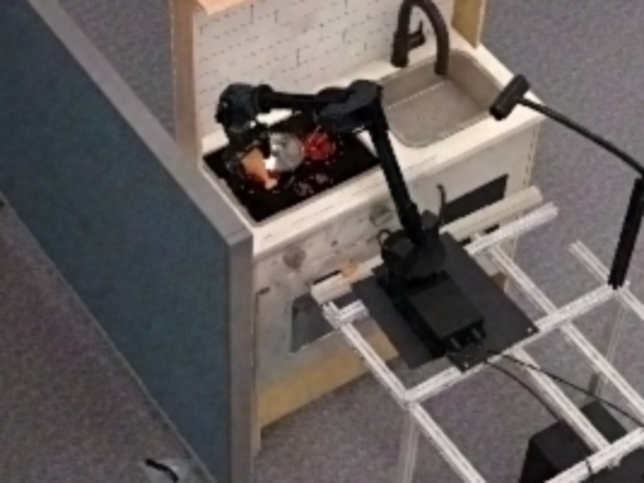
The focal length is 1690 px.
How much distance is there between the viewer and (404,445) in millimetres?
2777

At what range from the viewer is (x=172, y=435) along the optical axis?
133.09 inches

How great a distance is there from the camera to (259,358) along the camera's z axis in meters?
3.106

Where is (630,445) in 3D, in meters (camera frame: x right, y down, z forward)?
(0.485, 0.320, 2.634)

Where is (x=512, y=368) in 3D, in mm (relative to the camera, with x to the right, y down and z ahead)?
(399, 265, 3524)

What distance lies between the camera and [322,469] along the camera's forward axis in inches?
131.55

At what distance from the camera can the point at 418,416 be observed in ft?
8.789

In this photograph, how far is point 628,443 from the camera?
8.651 feet

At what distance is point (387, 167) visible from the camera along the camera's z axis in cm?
265.1

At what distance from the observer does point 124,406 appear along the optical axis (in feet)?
11.228

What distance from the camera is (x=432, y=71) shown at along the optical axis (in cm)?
320.1

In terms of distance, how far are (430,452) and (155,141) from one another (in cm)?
103.1

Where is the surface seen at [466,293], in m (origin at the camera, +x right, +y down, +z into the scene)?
(0.242, 0.087, 2.818)

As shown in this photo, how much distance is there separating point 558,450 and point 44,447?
1.044m
